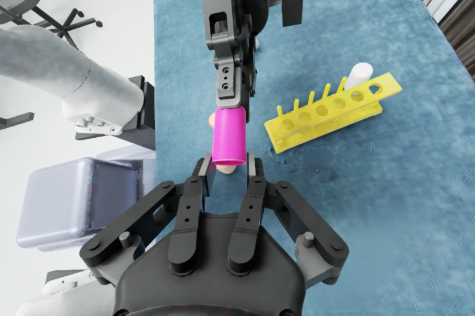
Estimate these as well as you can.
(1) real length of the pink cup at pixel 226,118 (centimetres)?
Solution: 5.6 centimetres
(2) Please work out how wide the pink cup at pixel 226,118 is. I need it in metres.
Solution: 0.029 metres
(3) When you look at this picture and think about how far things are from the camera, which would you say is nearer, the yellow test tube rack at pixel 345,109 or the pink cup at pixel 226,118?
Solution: the pink cup
